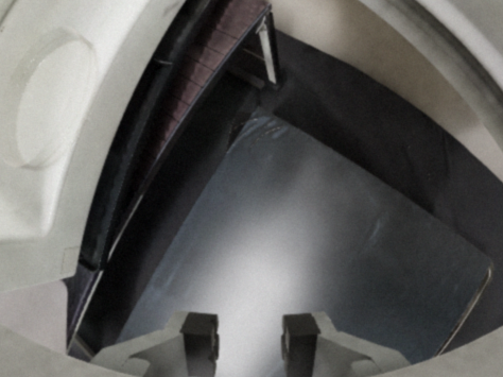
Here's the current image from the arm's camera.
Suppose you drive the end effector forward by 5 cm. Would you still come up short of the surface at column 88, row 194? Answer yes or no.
yes
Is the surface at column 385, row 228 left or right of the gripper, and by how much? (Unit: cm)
Around 9.9 cm right.
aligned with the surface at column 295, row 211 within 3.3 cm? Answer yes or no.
no
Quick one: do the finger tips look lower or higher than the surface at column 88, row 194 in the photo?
The finger tips are lower in the photo.
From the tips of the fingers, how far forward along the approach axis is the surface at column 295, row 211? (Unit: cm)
About 9.8 cm along the axis.
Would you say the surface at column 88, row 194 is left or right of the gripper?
The answer is left.
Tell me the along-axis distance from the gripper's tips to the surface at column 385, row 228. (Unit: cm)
Close to 8.7 cm.
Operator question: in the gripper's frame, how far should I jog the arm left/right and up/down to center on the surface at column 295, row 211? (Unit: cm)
The gripper should go 3.2 cm right and 3.4 cm up.
